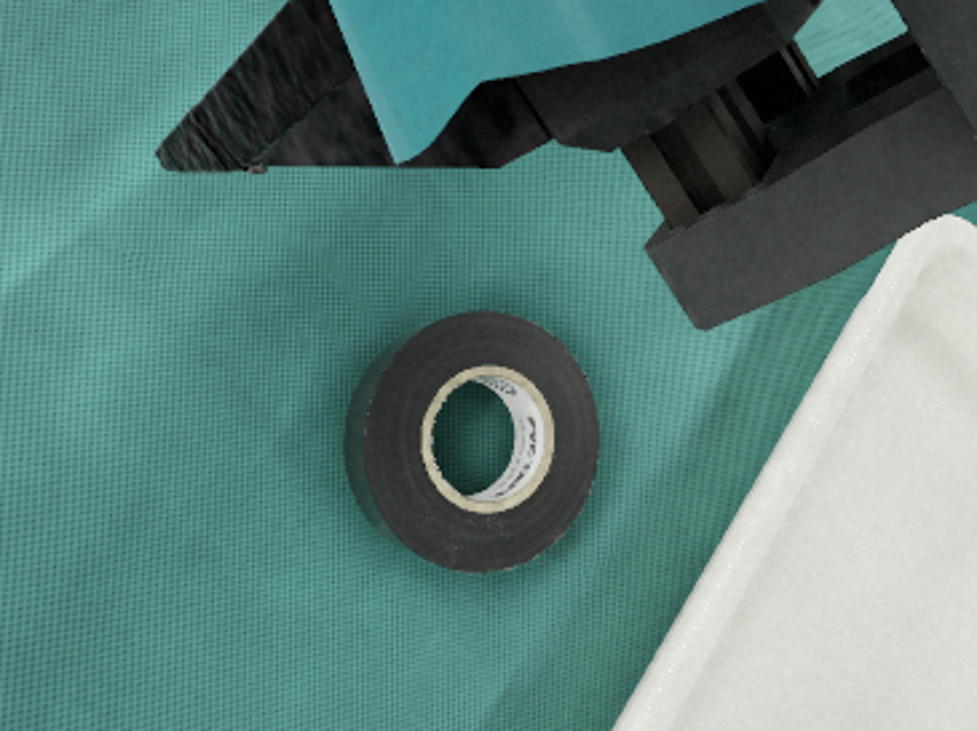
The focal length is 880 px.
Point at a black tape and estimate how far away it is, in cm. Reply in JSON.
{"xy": [547, 394], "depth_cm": 23.9}
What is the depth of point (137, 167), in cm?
21.9
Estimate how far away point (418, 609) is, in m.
0.233
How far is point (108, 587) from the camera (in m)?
0.200
